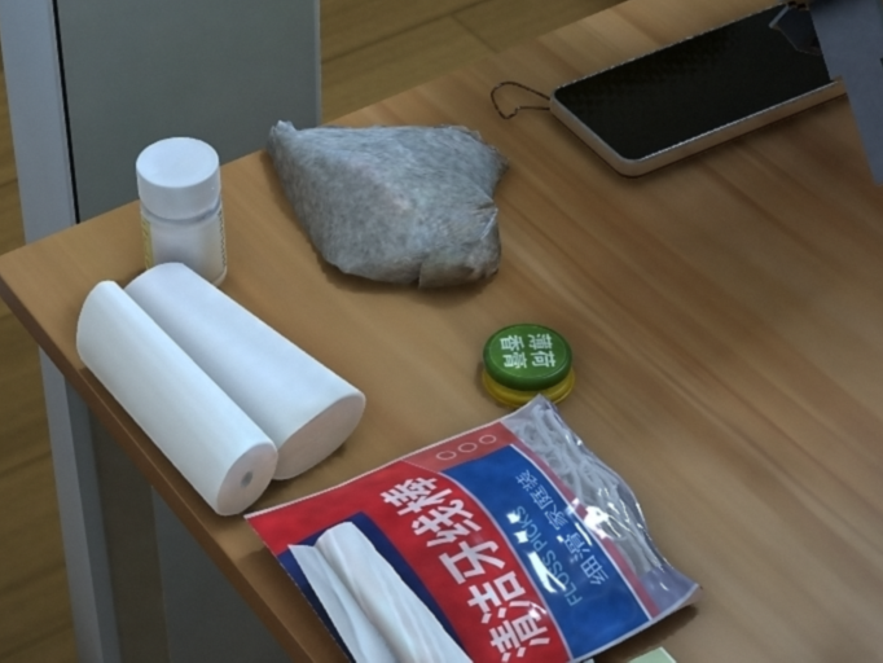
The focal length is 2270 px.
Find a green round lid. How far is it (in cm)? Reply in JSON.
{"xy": [521, 368], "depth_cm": 101.0}
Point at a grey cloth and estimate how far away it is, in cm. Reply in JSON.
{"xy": [421, 211], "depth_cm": 107.3}
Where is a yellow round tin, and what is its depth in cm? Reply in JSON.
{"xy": [563, 391], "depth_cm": 100.8}
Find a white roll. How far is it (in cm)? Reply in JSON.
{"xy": [109, 328], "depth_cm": 100.4}
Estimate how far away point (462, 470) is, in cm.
94.2
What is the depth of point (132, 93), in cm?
132.4
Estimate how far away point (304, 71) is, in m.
1.37
